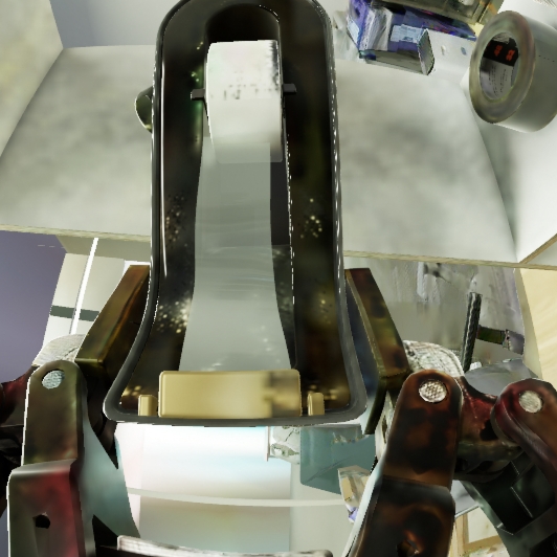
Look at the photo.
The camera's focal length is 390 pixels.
1. what is distance of pixel <443, 190> to the camera
In m, please.
Looking through the camera, pixel <443, 190> is about 0.391 m away.
2. I'd like the distance from the camera to pixel <123, 286>. In m, please.
Looking through the camera, pixel <123, 286> is about 0.091 m away.
3. how far away is the thick round ring at pixel <551, 84> from the camera in this shot
In m, please.
In this image, the depth of the thick round ring at pixel <551, 84> is roughly 0.268 m.
4. How far is pixel <428, 226> to the thick round ring at pixel <551, 84> (m)?
Between pixel <428, 226> and the thick round ring at pixel <551, 84>, the distance is 0.192 m.
5. Who's closer to the camera, pixel <428, 226> or pixel <221, 132>?
Looking at pixel <428, 226> and pixel <221, 132>, what sits nearer the lens is pixel <221, 132>.
6. Find the real distance, not the image one, between pixel <443, 190> and pixel <221, 132>. In m, please.
The actual distance between pixel <443, 190> and pixel <221, 132> is close to 0.355 m.
7. In this picture, how far from the camera is pixel <344, 355> (m)?
Judging by eye, pixel <344, 355> is 0.076 m from the camera.
